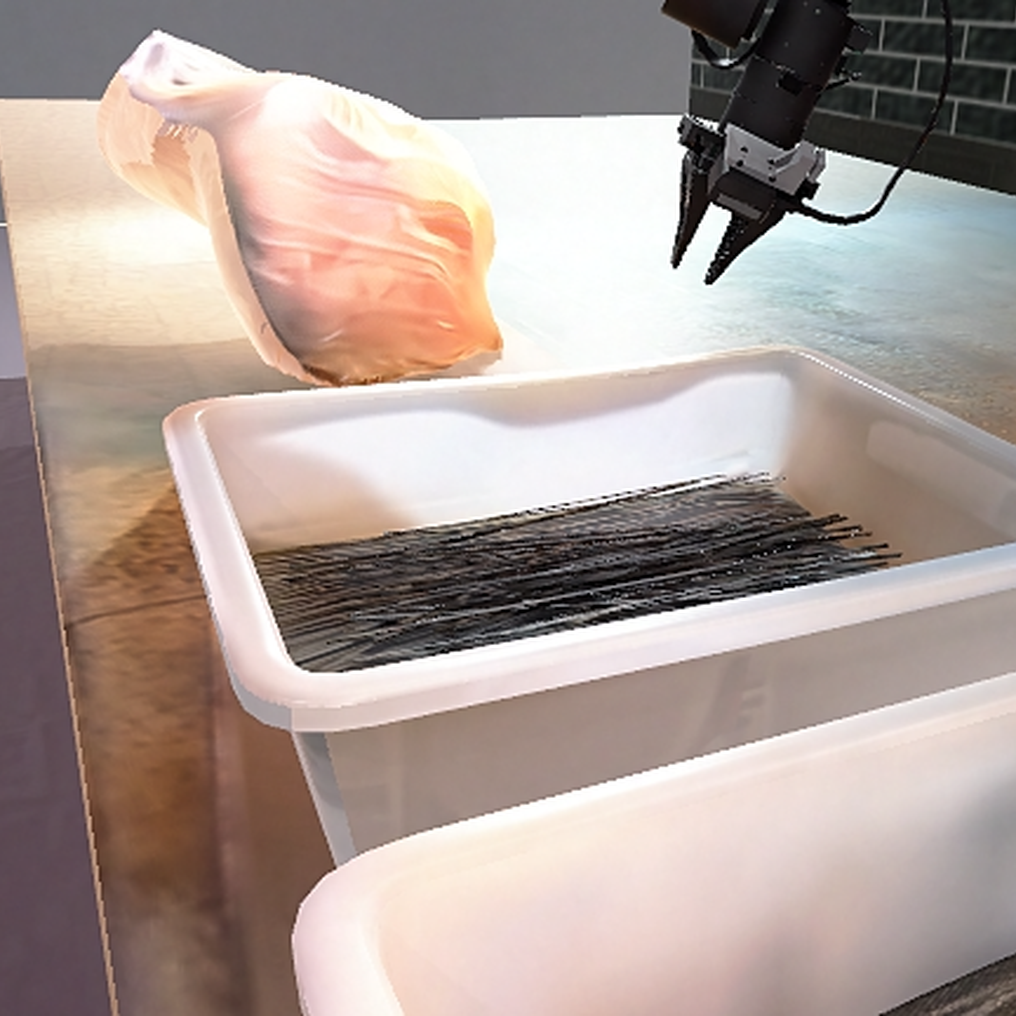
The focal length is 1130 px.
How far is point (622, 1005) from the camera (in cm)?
33.4
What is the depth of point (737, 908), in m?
0.345
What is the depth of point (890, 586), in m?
0.449
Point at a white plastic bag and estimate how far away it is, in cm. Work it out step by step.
Pixel: (405, 245)
Edges: (108, 163), (486, 289)
Size in pixels = sqrt((486 - 108)**2 + (289 - 163)**2) = 398 px
True size ~ 37.7 cm
Distance from the camera = focal length * true size / size in pixels = 1130 * 37.7 / 398 = 107.0 cm
